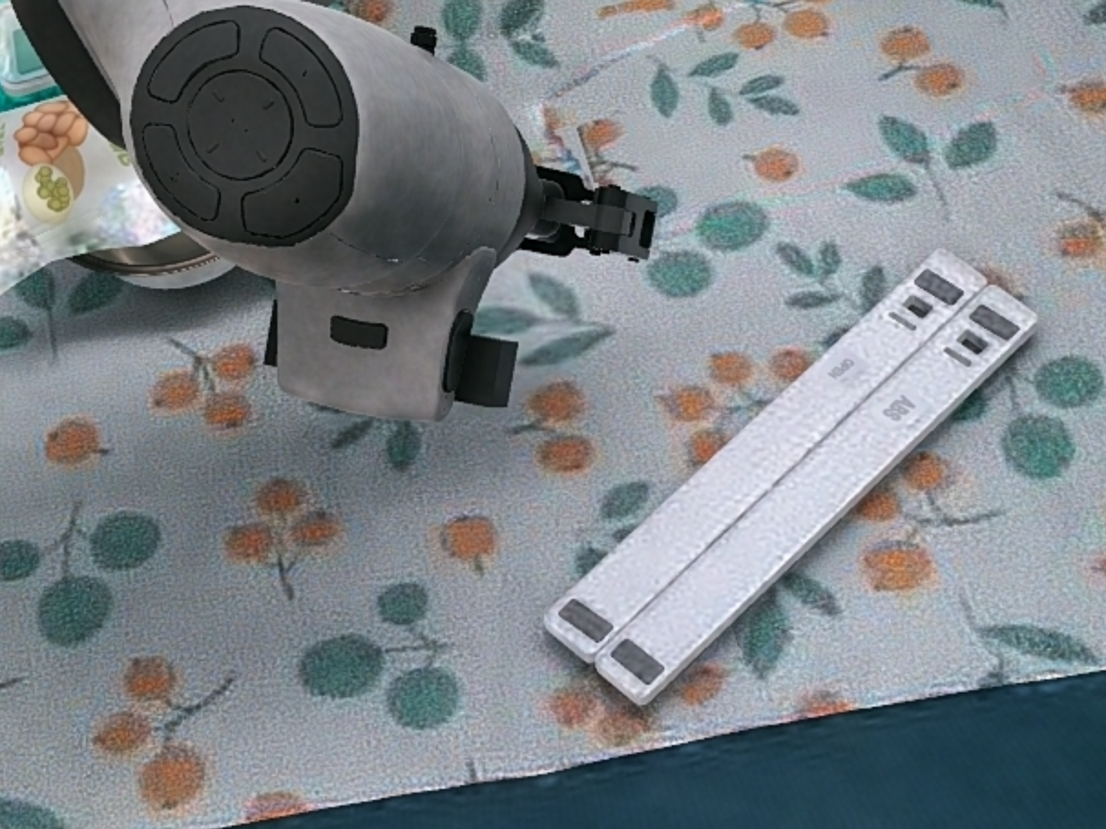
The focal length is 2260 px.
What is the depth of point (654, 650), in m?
0.943
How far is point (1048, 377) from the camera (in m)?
1.024
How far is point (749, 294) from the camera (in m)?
1.062
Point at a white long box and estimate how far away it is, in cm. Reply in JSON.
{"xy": [785, 506], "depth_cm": 97.7}
